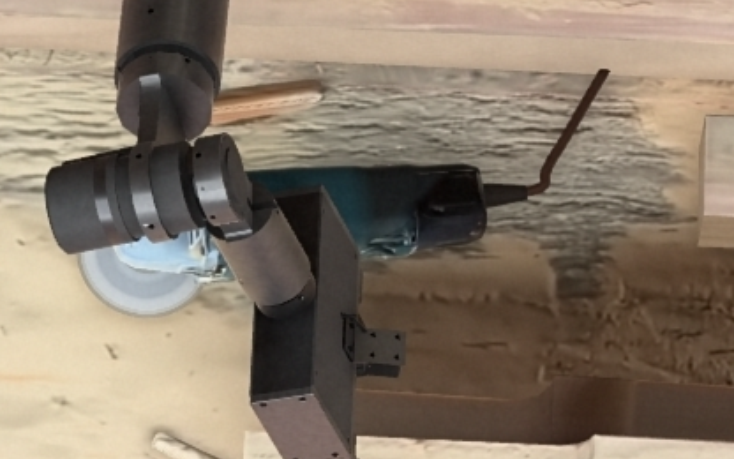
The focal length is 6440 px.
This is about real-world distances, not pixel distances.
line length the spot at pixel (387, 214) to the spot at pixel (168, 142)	0.4 m
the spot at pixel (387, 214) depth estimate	4.5 m
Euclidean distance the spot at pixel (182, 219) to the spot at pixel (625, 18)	0.6 m
